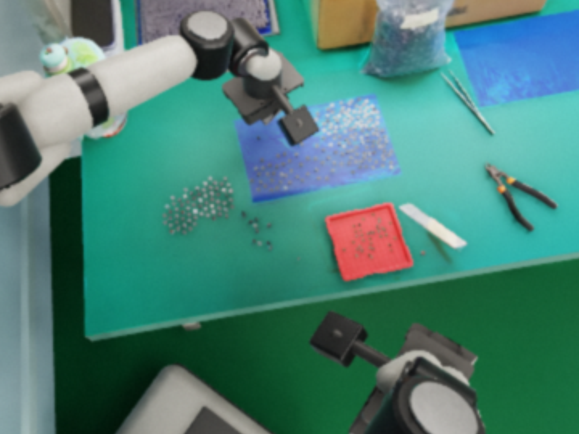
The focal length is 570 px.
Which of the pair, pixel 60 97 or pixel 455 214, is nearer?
pixel 60 97

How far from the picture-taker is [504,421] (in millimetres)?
1469

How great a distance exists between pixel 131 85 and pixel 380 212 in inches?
16.77

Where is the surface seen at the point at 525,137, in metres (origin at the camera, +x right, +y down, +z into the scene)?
(0.348, -0.120, 0.914)

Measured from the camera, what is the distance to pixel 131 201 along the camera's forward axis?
2.866 ft

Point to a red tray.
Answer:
(359,266)

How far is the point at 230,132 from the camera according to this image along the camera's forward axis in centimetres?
92.1

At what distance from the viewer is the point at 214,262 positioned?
0.835 metres

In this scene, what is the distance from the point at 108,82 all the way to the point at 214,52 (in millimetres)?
131

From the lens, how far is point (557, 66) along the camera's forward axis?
961mm

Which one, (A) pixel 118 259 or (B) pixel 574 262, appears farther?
(B) pixel 574 262

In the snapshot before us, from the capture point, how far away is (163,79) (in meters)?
0.616

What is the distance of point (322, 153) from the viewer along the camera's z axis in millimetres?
904

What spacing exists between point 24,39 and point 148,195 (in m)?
0.676

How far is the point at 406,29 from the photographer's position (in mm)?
852

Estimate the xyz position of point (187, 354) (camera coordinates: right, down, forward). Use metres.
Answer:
(-0.278, 0.372, 1.520)

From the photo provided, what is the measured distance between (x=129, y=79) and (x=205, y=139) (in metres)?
0.332

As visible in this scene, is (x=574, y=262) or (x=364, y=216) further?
(x=574, y=262)

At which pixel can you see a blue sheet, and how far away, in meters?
[554, 47], 0.975 meters

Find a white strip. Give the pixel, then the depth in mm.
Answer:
(430, 227), 854 mm
